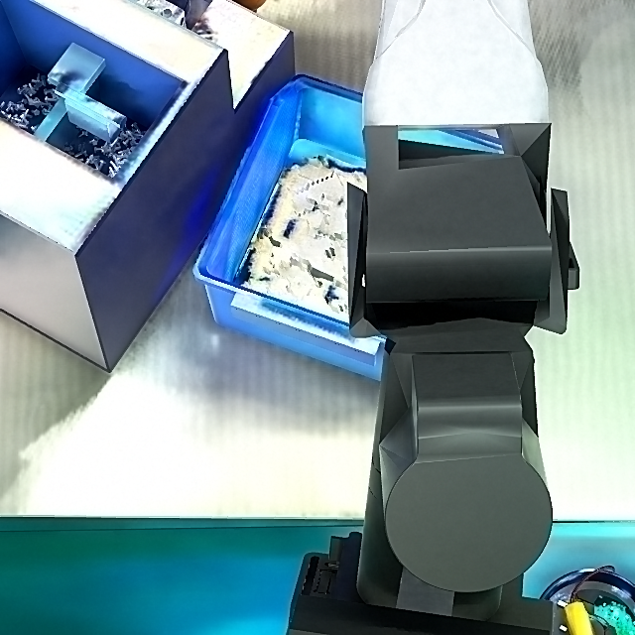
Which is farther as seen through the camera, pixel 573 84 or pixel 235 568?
pixel 573 84

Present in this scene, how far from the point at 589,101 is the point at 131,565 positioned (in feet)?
1.09

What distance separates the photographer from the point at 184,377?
0.98 metres

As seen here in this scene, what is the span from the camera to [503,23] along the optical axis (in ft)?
2.34

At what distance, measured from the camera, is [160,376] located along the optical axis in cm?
98.3

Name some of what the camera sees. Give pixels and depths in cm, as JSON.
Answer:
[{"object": "yellow battery", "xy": [573, 610], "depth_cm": 92.3}]

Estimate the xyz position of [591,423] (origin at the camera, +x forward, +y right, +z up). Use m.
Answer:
(0.970, 0.131, -0.051)

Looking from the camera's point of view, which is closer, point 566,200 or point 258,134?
point 566,200

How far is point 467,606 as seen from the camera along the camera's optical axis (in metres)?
0.78

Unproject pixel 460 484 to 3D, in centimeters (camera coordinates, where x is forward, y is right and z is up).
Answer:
(68.2, 4.8, -5.6)

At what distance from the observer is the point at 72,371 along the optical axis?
0.98 metres

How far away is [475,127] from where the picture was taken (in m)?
0.75

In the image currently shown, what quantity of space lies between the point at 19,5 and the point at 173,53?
0.08m

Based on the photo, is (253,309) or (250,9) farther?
(250,9)

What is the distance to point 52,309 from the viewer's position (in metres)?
0.95

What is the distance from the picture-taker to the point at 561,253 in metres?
0.73

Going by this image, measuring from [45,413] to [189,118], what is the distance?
170 mm

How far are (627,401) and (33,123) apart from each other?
0.31 meters
